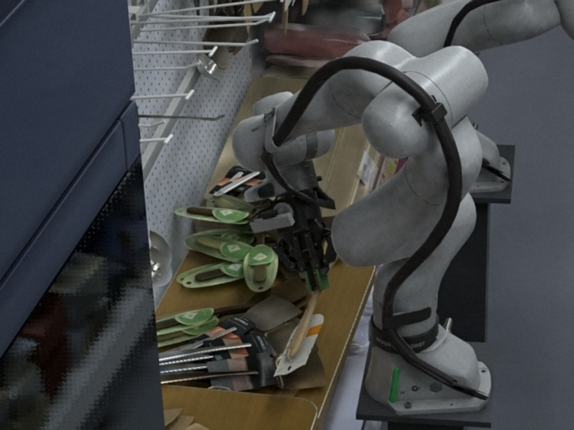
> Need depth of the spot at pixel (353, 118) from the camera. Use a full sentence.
The spot at pixel (353, 118) has a depth from the camera of 2.75 m.
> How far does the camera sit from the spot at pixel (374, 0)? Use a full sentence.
The spot at pixel (374, 0) is at a depth of 4.30 m.
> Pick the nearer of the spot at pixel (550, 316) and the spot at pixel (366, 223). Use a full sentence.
In the depth comparison of the spot at pixel (550, 316) and the spot at pixel (366, 223), the closer one is the spot at pixel (366, 223).
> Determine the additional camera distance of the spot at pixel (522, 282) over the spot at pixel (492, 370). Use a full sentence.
The depth gap between the spot at pixel (492, 370) and the farther spot at pixel (522, 282) is 1.33 m.
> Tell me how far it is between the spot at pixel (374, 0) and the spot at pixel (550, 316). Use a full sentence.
The segment joining the spot at pixel (374, 0) and the spot at pixel (550, 316) has a length of 0.91 m.
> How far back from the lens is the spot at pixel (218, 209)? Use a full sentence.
The distance between the lens and the spot at pixel (218, 209) is 3.57 m.
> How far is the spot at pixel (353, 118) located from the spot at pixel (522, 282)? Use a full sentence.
In the real scene, the spot at pixel (353, 118) and the spot at pixel (522, 282) are separated by 1.79 m, point to point.
